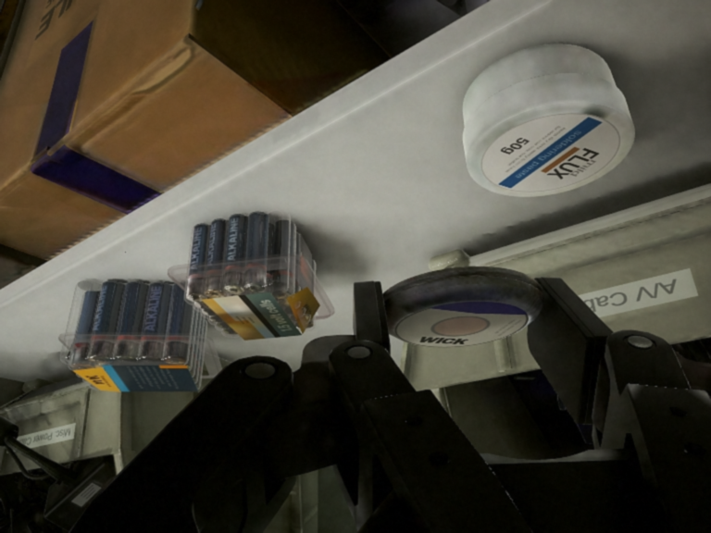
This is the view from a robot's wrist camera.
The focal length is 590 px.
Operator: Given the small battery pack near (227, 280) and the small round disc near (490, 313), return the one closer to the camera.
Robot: the small round disc
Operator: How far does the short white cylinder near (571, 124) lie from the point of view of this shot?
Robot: 20.1 centimeters
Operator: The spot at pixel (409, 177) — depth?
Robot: 27.8 centimeters
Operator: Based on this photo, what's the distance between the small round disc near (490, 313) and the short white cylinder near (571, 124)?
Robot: 9.1 centimeters
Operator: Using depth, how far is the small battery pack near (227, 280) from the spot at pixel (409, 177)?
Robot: 10.0 centimeters
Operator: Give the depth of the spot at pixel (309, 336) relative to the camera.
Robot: 46.5 centimeters
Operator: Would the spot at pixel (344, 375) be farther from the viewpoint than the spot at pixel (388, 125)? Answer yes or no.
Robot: no
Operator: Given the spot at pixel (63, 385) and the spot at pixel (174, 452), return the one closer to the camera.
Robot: the spot at pixel (174, 452)
